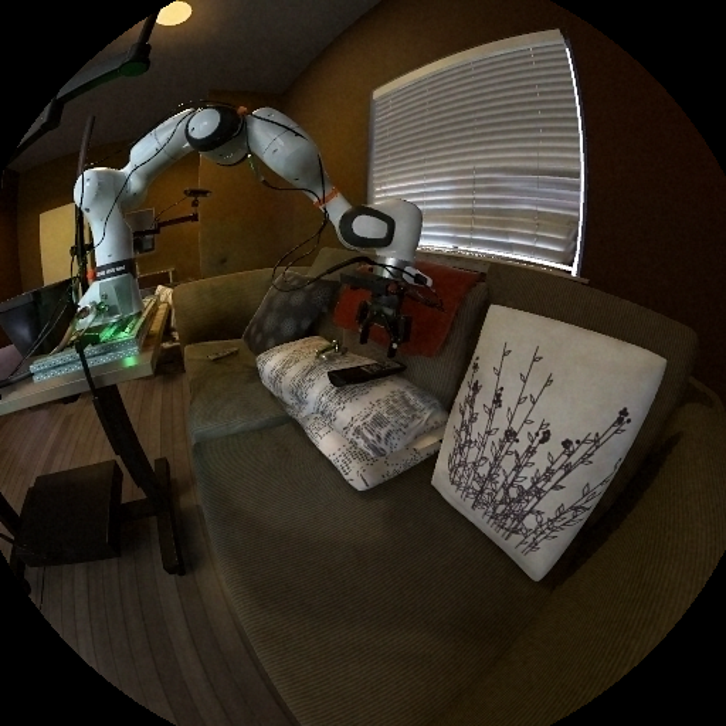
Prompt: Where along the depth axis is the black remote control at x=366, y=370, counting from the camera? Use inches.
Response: 26.3

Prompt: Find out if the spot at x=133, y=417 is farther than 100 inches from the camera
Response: No

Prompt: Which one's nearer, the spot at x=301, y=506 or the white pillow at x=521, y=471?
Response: white pillow at x=521, y=471

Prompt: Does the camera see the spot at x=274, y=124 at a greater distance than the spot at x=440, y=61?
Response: No

